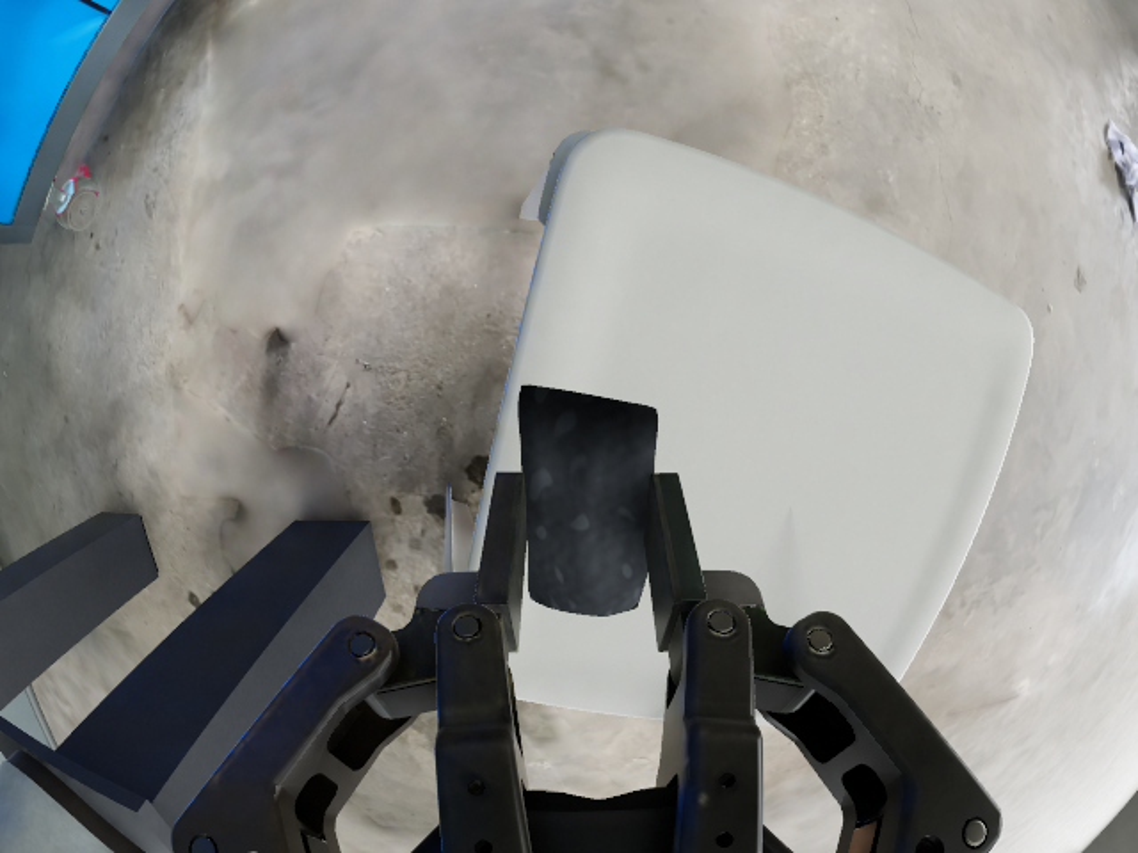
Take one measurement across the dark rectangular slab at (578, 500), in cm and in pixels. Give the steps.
Physical size ≈ 3.0 cm
Edges: (526, 497), (647, 506)
Size in the image = sqrt((647 - 526)^2 + (506 - 497)^2) = 121 px
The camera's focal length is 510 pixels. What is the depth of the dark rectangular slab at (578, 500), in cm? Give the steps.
Distance from the camera = focal length * physical size / size in the image = 510 * 3.0 / 121 = 12.6 cm
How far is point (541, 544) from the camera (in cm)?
12.9
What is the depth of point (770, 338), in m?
0.240
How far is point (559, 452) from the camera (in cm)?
12.1
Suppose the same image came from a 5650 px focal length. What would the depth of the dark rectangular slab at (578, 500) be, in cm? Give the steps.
Distance from the camera = focal length * physical size / size in the image = 5650 * 3.0 / 121 = 140.1 cm
